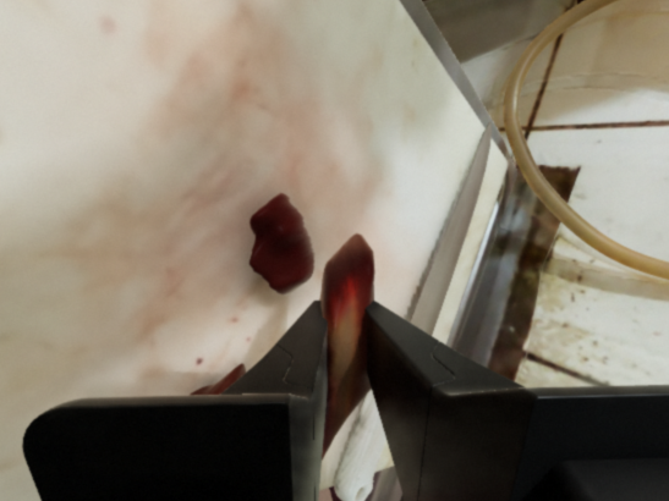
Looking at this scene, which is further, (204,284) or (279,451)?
(204,284)

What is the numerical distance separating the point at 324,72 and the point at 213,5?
7.2 centimetres

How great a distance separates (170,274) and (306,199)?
92 mm

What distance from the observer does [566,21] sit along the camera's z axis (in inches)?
15.98

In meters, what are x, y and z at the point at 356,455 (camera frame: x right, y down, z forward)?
(0.017, 0.174, 0.292)

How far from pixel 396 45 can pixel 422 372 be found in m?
0.242

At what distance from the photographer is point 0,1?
0.100 m

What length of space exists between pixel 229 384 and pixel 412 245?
19.9cm

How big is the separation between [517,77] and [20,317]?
1.705 ft

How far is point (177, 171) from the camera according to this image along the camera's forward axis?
0.152 m

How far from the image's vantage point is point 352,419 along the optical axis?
1.010 ft

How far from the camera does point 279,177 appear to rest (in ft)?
0.634

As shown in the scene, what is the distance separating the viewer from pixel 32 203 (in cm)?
11.8

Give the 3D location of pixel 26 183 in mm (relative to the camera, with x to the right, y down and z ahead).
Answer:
(-113, -24, 115)

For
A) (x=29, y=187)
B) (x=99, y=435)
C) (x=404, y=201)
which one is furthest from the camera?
(x=404, y=201)

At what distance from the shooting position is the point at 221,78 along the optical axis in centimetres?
15.6

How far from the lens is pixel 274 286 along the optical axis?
0.581ft

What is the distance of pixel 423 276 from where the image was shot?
0.340m

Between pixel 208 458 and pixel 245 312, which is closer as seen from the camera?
pixel 208 458

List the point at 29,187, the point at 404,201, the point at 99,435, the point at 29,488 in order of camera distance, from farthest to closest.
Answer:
1. the point at 404,201
2. the point at 29,488
3. the point at 29,187
4. the point at 99,435

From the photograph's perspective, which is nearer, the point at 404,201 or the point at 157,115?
the point at 157,115

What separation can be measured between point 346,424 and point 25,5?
32.9 cm

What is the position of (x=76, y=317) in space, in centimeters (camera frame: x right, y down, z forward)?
(-11.0, 2.8, 13.6)
